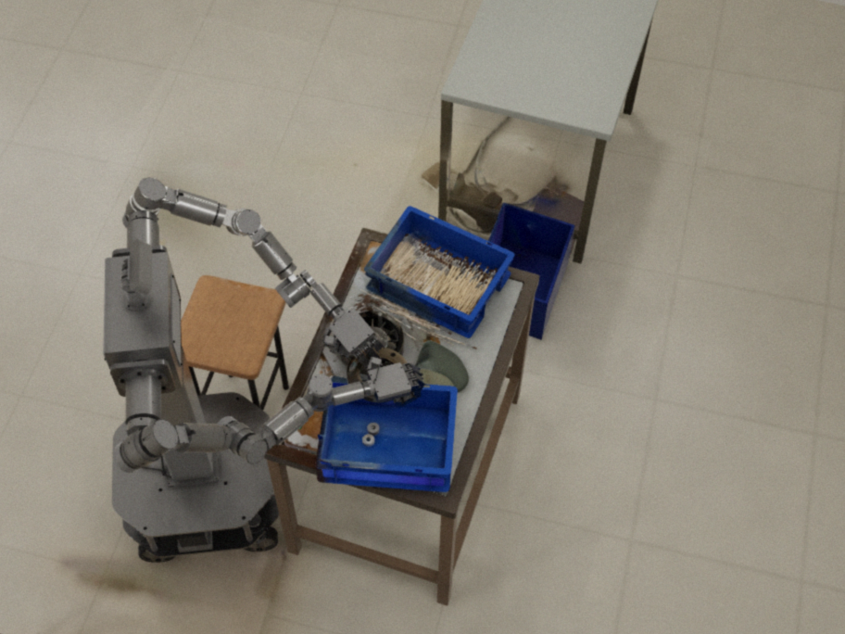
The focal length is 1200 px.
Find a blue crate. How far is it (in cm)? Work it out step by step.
Position in the image: (397, 294)
Edges: (381, 243), (491, 296)
Apparent span = sqrt((491 - 381)**2 + (296 - 243)**2) = 122 px
Physical span ~ 40.7 cm
Distance = focal length * physical span / apparent span = 1200 * 40.7 / 122 = 400.3 cm
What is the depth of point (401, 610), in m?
4.225
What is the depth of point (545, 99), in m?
4.415
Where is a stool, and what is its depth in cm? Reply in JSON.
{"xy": [225, 329], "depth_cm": 412.6}
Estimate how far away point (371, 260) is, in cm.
390.7
